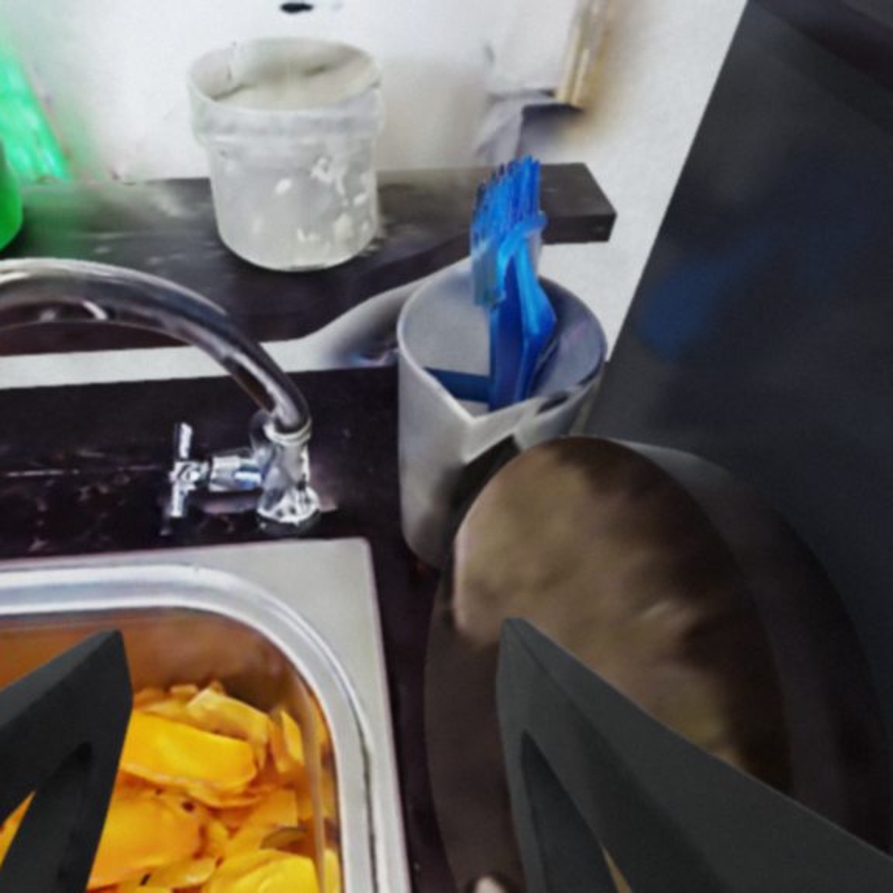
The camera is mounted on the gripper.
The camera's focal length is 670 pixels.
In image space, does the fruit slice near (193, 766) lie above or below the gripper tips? below
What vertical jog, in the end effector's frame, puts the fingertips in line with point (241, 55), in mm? up 106 millimetres
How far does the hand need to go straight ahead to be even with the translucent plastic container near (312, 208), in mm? 243 millimetres
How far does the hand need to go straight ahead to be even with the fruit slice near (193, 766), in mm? 217 millimetres
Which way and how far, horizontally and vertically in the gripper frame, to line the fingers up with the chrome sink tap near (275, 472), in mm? left 40 millimetres, then down 98 millimetres
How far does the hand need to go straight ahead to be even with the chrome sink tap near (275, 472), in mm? 254 millimetres
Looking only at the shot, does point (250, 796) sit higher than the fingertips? no
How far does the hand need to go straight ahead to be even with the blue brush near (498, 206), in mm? 166 millimetres
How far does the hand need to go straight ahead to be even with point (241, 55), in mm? 291 millimetres
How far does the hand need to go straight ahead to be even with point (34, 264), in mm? 140 millimetres
